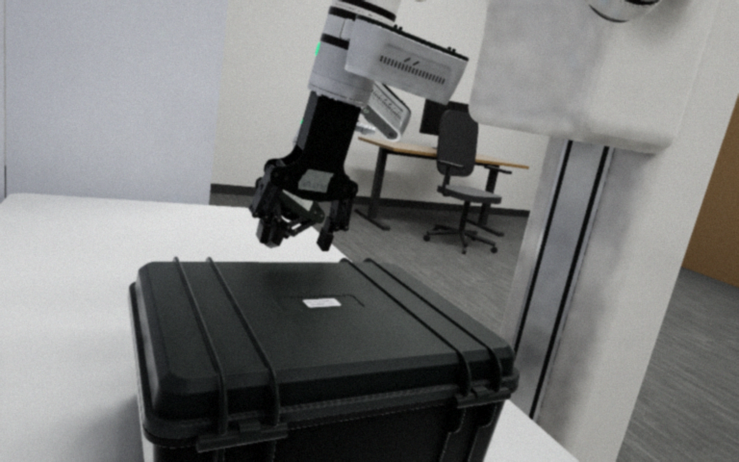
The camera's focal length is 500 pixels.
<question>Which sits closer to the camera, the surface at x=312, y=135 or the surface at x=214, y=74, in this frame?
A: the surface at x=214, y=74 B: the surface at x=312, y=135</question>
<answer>B</answer>
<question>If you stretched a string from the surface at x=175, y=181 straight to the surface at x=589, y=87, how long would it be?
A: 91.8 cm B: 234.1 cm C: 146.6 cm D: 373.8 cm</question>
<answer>A</answer>
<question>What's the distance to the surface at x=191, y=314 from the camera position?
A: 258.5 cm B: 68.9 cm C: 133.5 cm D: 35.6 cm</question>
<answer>D</answer>
